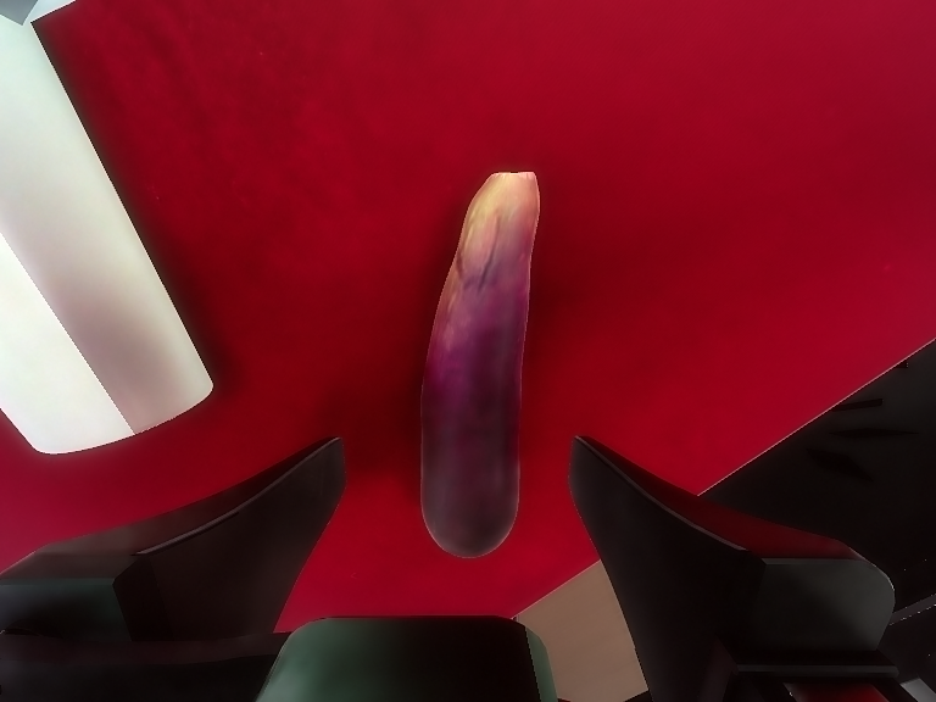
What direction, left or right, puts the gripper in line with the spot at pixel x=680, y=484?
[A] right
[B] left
[A] right
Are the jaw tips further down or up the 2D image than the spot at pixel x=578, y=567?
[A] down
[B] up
[B] up
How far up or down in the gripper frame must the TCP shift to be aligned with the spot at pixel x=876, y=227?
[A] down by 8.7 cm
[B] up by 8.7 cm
[B] up by 8.7 cm
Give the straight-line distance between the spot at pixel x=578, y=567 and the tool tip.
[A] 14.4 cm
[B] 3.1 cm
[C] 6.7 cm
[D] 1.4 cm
[A] 14.4 cm
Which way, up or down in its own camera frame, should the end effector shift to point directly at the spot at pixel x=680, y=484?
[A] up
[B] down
[B] down
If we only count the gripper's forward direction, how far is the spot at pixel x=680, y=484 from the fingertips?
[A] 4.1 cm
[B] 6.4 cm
[A] 4.1 cm
